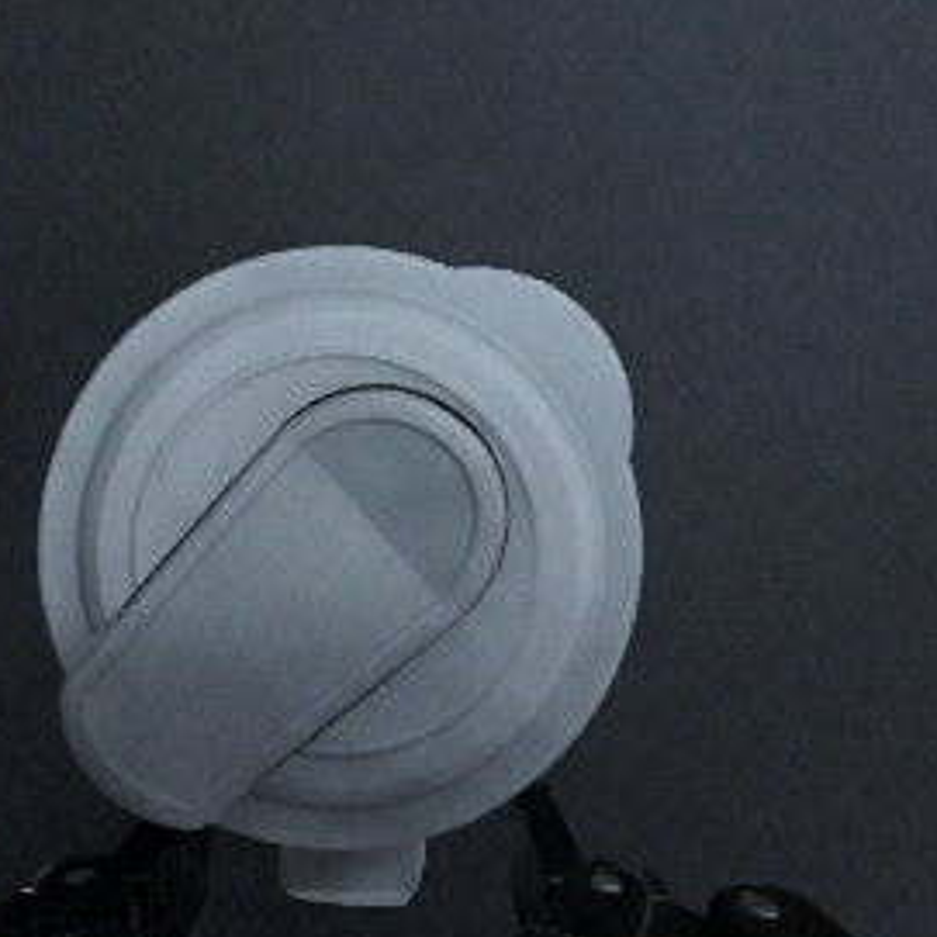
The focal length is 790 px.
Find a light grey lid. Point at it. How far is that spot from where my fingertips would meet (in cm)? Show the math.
Where the fingertips would meet: at (361, 819), depth ≈ 15.9 cm
Light grey lid: at (427, 499), depth ≈ 10.6 cm
Forward = object depth - fingertip depth = 10.6 - 15.9 = -5.3 cm
Right of the fingertips ≈ 1.1 cm
Down from the fingertips ≈ -6.3 cm
Straight-line distance = sqrt(forward^2 + right^2 + down^2) = sqrt((-5.3)^2 + 1.1^2 + (-6.3)^2) = 8.3 cm
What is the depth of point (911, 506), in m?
0.347
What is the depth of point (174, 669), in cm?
10.8
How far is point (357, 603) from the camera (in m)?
0.108
